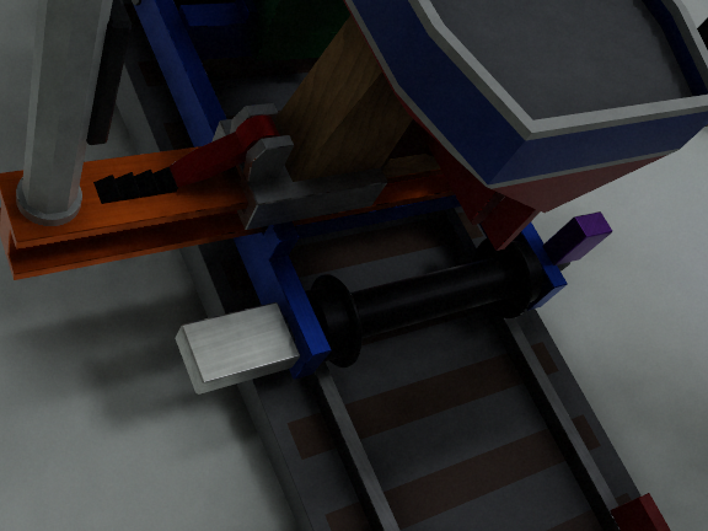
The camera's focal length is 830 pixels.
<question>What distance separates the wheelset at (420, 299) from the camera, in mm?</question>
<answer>307 mm</answer>
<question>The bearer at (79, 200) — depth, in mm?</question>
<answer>237 mm</answer>
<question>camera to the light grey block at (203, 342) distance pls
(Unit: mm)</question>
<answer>269 mm</answer>
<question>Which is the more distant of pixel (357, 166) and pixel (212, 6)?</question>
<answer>Pixel (212, 6)</answer>
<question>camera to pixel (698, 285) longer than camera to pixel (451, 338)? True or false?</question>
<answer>True</answer>
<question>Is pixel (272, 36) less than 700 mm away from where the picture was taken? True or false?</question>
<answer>True</answer>
